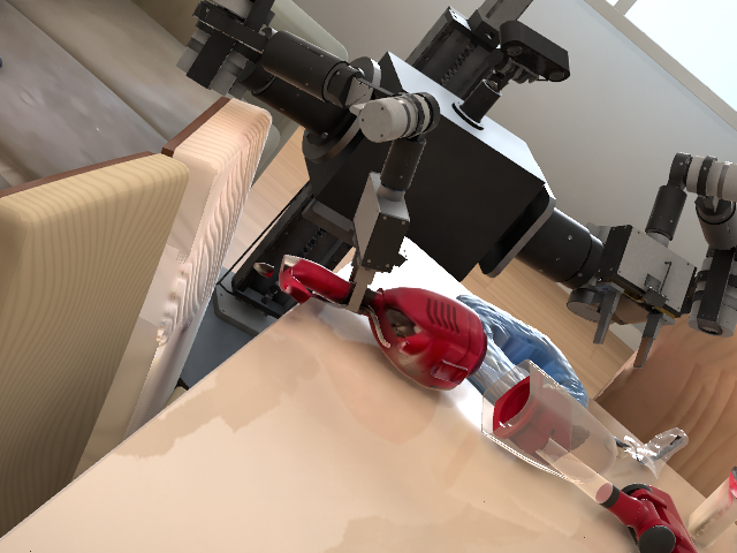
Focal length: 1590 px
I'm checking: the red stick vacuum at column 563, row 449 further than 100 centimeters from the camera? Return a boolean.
True
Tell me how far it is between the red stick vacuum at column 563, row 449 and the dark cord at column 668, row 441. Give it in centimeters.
48
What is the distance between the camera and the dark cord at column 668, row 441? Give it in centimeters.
270
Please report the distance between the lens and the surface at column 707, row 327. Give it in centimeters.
263
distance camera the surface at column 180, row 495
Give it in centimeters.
166
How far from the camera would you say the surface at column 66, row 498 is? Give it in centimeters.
153
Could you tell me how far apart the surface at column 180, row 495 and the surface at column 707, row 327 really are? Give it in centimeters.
124
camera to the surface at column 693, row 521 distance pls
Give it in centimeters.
255
